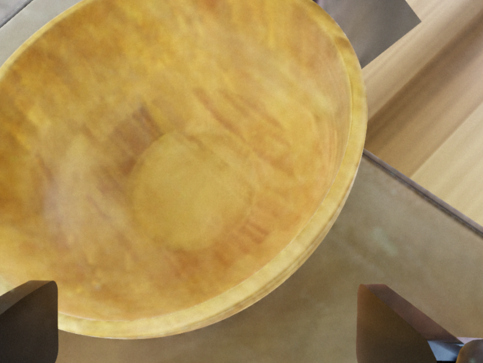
Centering the claw on the wooden bowl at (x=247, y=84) means moving it 2.5 centimetres right and 10.9 centimetres up.
In the left-right direction, the spot at (x=246, y=167) is displaced from the claw by 2.4 centimetres right.
The lateral correction needed for the spot at (x=31, y=144) is to the left.
